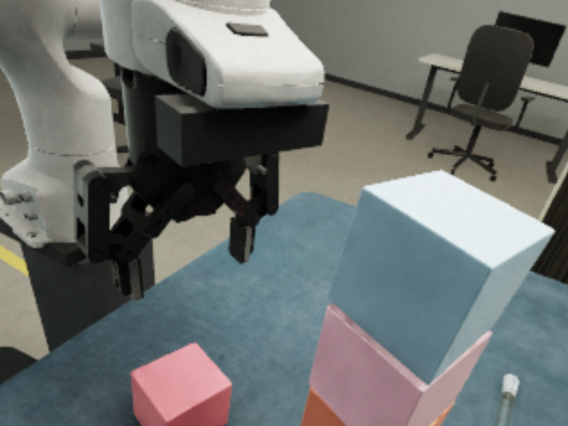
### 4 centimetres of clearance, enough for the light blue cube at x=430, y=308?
no

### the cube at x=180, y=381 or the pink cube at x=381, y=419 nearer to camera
the pink cube

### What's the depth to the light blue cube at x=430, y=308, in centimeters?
18.1 centimetres

